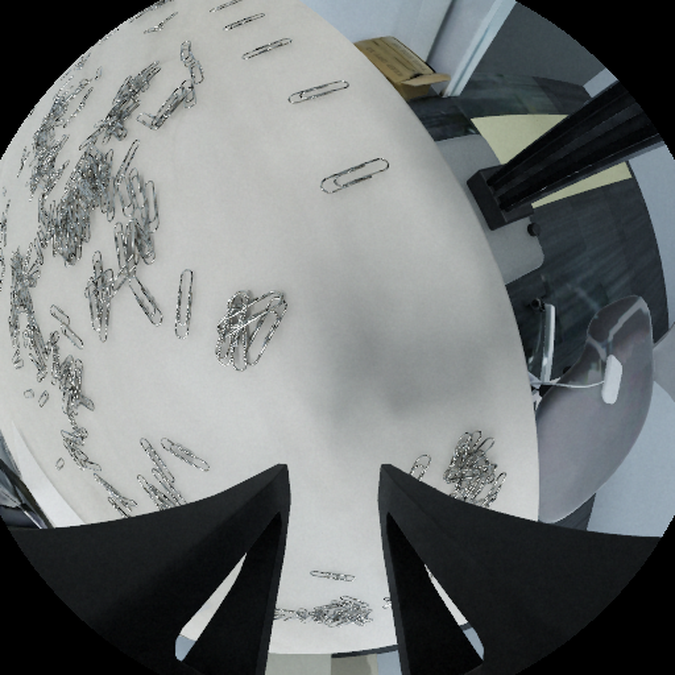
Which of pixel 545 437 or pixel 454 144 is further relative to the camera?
pixel 454 144

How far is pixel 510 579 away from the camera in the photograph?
1.2 centimetres

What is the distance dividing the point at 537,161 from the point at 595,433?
0.593m

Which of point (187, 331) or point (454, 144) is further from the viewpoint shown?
point (454, 144)

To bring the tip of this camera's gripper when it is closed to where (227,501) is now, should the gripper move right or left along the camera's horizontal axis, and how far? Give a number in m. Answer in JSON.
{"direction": "left", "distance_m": 0.017}

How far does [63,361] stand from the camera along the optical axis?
9.6 centimetres

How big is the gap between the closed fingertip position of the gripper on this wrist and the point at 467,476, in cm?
7.2

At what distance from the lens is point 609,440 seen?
1.189 ft

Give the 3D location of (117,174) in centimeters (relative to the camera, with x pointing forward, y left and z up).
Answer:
(8.3, 11.4, 8.4)

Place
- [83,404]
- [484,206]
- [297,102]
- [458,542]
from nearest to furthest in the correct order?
[458,542] → [297,102] → [83,404] → [484,206]

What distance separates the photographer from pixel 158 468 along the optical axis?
10.3cm

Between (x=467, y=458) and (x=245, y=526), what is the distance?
0.328ft

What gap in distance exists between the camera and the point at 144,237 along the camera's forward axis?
8.8cm

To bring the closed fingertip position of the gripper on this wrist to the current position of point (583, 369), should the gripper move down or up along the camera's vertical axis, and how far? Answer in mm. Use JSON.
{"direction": "down", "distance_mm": 22}

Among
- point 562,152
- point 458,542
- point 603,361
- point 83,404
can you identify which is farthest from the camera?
point 603,361

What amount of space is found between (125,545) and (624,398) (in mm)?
793

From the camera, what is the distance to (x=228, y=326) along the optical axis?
0.301ft

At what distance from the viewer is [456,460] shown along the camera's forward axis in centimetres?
10.0

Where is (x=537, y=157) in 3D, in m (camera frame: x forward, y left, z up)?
(0.318, -0.388, 0.350)

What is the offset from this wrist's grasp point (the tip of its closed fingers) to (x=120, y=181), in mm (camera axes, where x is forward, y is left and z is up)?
(15, 109, 122)

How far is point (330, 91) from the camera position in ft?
0.259

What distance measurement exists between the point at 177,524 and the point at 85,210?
0.164m

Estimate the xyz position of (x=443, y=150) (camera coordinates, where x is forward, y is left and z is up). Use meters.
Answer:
(0.568, -0.299, 0.526)

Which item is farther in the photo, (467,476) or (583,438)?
(583,438)

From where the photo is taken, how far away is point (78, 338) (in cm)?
9.5

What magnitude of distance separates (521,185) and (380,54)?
768 mm

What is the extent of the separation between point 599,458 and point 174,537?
0.811m
